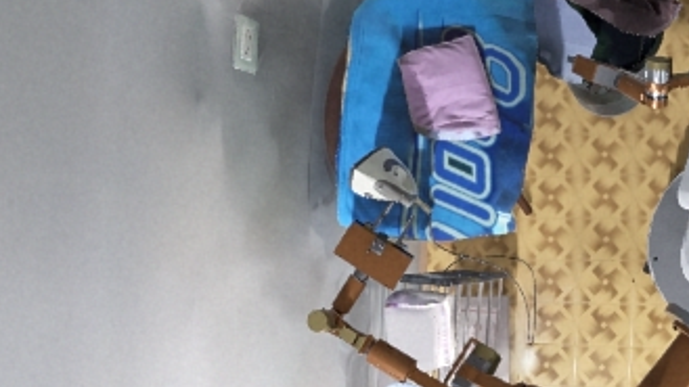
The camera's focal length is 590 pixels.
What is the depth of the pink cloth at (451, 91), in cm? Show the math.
True span ≈ 19.1 cm
Opposite edges: (408, 104), (487, 82)
Apparent span = √((487 − 408)² + (104 − 82)²) = 82 px
Distance from the camera = focal length × true span / apparent span = 590 × 19.1 / 82 = 137.4 cm
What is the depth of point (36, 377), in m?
0.812
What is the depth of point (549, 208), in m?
2.093
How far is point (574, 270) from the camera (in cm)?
203.0
